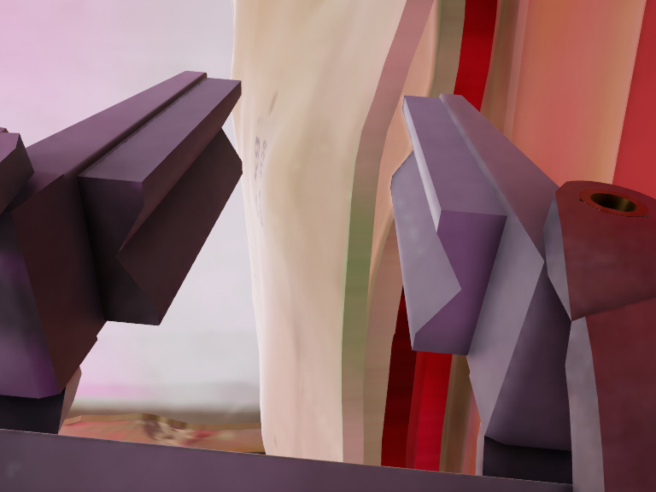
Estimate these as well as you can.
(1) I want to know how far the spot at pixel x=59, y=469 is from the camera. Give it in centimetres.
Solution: 2.5 centimetres
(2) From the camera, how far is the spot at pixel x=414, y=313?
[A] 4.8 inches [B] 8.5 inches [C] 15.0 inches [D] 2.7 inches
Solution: D
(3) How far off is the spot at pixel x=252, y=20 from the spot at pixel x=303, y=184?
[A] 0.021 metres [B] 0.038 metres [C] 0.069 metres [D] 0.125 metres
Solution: D
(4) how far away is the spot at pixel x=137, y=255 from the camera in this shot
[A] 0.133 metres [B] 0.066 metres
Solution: B
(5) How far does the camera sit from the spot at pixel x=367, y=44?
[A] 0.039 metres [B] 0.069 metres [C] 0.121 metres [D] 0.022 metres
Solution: C
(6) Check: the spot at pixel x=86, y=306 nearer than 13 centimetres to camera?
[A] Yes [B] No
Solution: A
